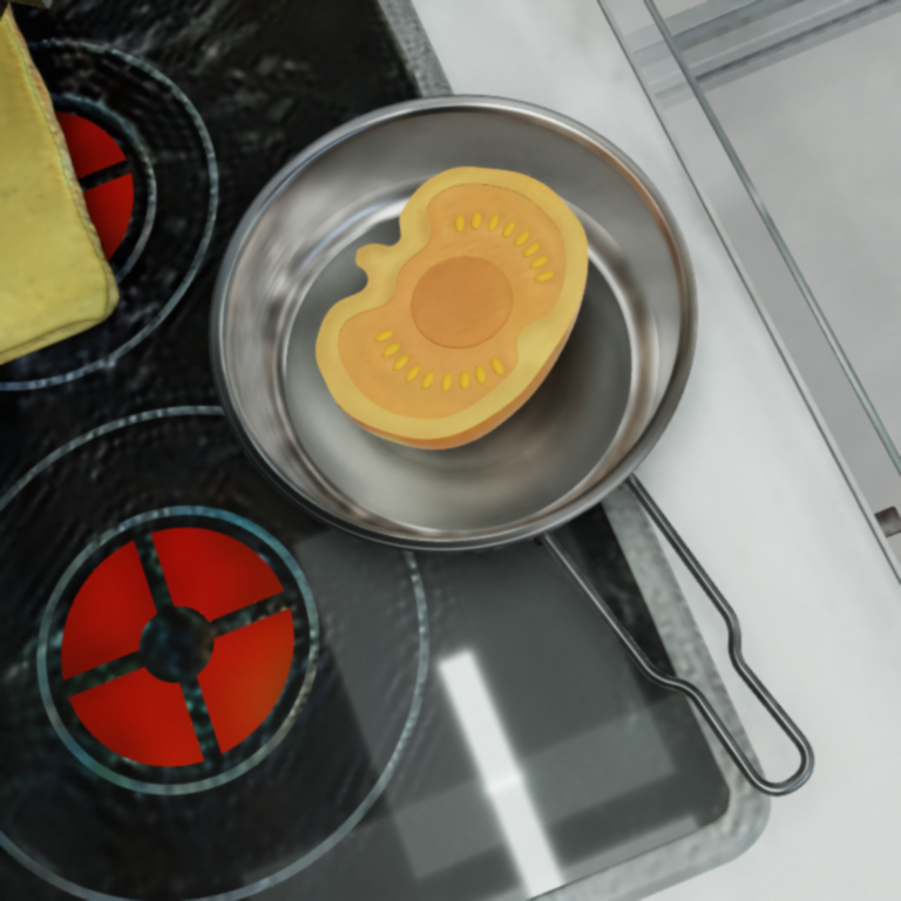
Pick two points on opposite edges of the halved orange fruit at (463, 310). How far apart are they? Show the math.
Physical size ≈ 4.7 cm
Edge pixels: (355, 258), (558, 357)
Apparent size = √((558 − 355)² + (357 − 258)²) = 226 px
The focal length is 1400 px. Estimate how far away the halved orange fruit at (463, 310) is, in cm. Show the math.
Depth = focal length × physical size / apparent size = 1400 × 4.7 / 226 = 29.1 cm
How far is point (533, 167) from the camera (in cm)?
30.3
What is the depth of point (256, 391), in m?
0.295
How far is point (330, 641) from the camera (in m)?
0.294
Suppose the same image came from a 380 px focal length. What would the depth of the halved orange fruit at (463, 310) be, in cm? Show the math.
Depth = focal length × physical size / apparent size = 380 × 4.7 / 226 = 7.9 cm
